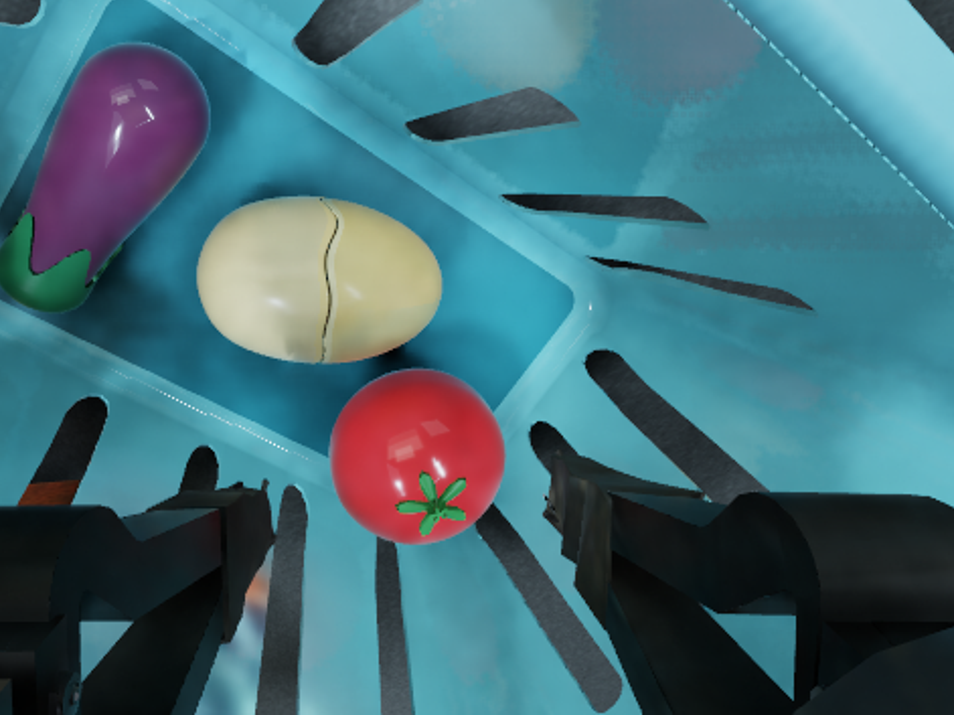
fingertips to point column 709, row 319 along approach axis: 26mm
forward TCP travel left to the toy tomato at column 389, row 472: 29mm
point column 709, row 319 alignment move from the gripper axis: right: 78mm, up: 39mm
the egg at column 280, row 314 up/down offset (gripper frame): up: 41mm
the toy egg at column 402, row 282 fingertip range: 50mm
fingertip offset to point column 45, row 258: left: 87mm, up: 54mm, forward: 15mm
